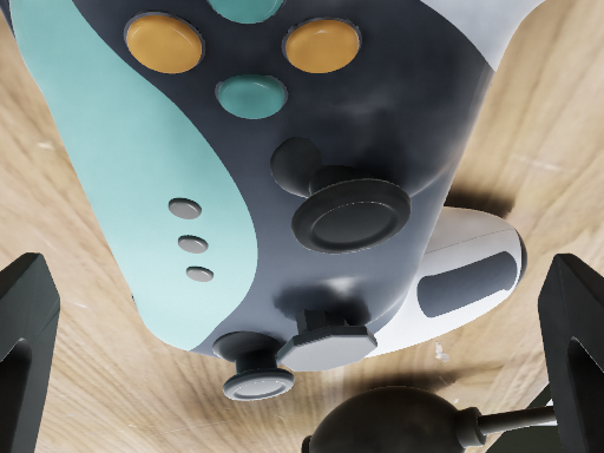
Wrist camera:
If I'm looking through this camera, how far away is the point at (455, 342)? 29.2 centimeters
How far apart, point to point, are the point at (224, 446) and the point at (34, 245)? 29.3 centimeters
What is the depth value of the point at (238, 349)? 15.6 centimeters
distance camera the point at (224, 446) 46.5 centimeters
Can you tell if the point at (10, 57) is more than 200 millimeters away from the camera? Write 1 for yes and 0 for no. 0
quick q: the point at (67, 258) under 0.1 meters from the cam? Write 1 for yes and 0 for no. 0
